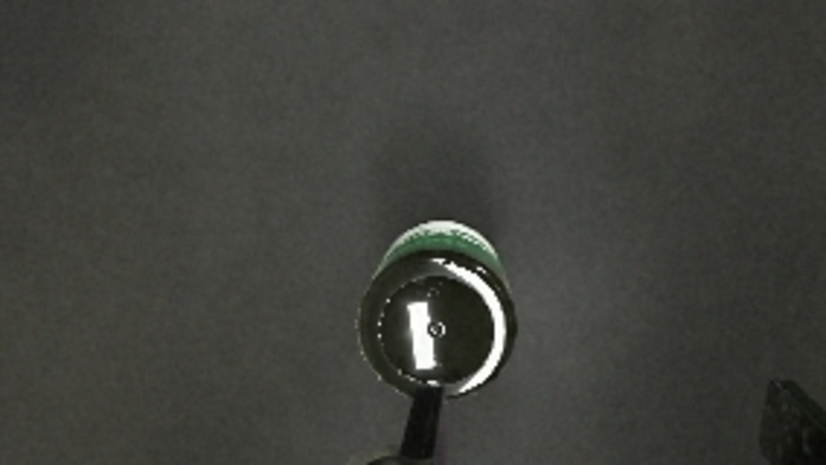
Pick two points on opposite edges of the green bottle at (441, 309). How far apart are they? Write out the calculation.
Actual span ≈ 6.1 cm
Edge pixels: (358, 309), (514, 309)
Span in the image = 514 − 358 = 156 px
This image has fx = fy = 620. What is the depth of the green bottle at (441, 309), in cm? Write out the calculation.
Depth = focal length × actual span / span in the image = 620 × 6.1 / 156 = 24.2 cm
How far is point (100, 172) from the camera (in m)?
0.329
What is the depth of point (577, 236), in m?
0.351
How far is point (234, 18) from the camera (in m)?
0.307
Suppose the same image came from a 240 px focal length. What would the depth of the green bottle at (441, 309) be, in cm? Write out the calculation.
Depth = focal length × actual span / span in the image = 240 × 6.1 / 156 = 9.4 cm
